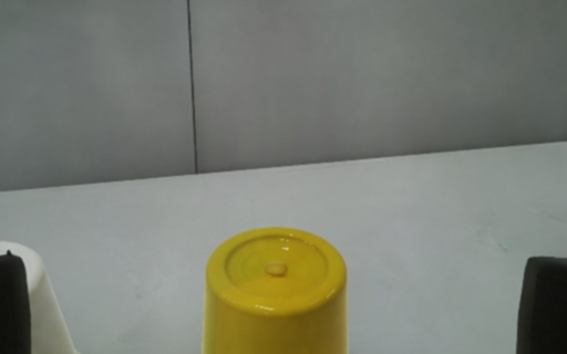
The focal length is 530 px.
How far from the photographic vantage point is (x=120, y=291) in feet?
0.963

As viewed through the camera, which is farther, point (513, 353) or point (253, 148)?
point (253, 148)

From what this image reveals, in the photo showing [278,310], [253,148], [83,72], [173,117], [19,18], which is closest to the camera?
[278,310]

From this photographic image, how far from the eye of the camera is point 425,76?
432 millimetres

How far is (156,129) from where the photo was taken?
398 mm

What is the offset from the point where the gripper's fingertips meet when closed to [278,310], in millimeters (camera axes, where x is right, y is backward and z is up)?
(0, -69, -18)

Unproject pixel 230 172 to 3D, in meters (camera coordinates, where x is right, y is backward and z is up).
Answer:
(-0.042, -0.423, 0.004)

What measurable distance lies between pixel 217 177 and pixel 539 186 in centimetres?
24.8

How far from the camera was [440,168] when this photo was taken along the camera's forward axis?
0.434m

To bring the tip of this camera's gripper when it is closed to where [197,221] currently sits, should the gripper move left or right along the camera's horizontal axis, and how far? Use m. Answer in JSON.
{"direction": "left", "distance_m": 0.056}

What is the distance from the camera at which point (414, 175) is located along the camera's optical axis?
0.423m

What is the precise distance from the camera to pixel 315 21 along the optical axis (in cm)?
39.1

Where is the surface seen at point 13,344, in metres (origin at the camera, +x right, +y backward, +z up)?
(-0.045, -0.088, -0.028)

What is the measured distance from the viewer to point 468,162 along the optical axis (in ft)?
1.462

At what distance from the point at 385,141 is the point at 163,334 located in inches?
10.25

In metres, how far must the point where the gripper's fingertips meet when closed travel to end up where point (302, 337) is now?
0.080

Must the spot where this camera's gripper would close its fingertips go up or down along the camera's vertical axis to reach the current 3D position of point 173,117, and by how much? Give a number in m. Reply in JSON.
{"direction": "up", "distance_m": 0.067}

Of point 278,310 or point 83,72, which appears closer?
point 278,310

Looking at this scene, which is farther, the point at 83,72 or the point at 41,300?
the point at 83,72

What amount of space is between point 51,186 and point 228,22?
179 millimetres

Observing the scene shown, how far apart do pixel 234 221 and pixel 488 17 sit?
0.257 m

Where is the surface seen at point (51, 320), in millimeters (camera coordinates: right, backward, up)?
(-79, -181, -49)

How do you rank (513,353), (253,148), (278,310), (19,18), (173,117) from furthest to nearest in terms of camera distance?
(253,148)
(173,117)
(19,18)
(513,353)
(278,310)

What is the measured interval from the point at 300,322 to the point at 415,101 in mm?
312

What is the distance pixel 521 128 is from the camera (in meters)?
0.477

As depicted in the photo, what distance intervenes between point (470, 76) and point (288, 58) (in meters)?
0.156

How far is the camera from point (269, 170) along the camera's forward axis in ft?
1.396
